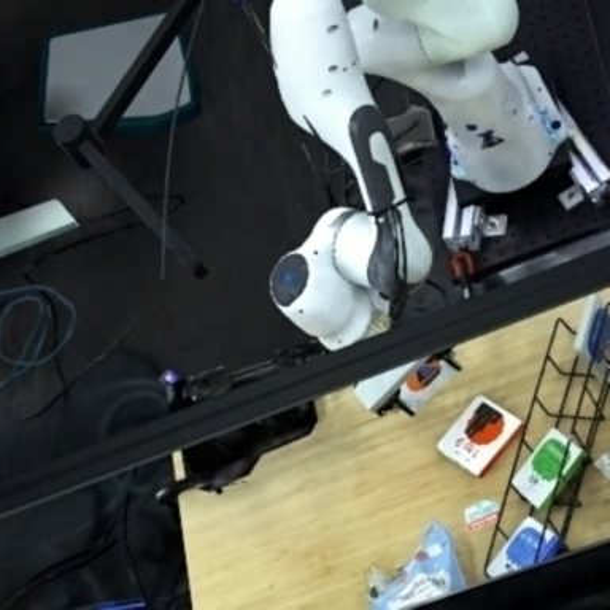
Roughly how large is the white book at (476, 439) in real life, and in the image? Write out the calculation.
Physical size ≈ 10.0 cm
Edges: (457, 463), (502, 409)
Size in the image = √((502 − 457)² + (463 − 409)²) = 70 px
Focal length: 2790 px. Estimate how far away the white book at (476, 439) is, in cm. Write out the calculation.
Distance from the camera = focal length × physical size / size in the image = 2790 × 10.0 / 70 = 398.6 cm
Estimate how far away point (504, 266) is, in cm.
416.6
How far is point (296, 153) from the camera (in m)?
5.446
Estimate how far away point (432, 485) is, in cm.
396.7
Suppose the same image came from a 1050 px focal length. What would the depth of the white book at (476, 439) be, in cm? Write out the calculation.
Distance from the camera = focal length × physical size / size in the image = 1050 × 10.0 / 70 = 150.0 cm
